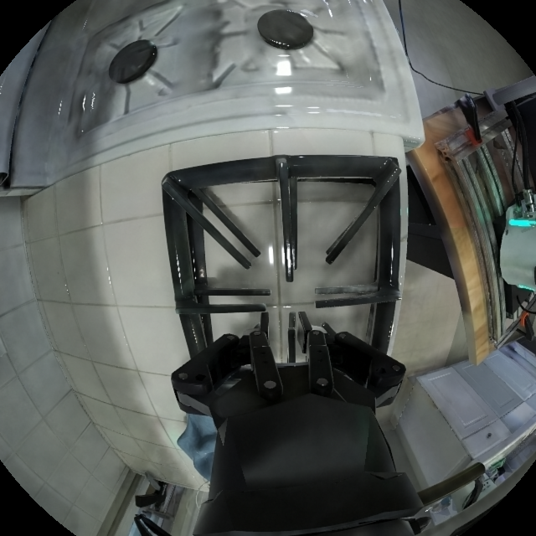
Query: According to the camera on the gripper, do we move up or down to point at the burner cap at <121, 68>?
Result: up
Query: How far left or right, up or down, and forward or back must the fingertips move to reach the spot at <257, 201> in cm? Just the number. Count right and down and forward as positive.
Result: (-2.4, -10.7, +5.3)
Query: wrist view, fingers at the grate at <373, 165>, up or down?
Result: up
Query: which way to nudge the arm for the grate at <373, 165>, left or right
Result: right
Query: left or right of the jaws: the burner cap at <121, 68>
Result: left
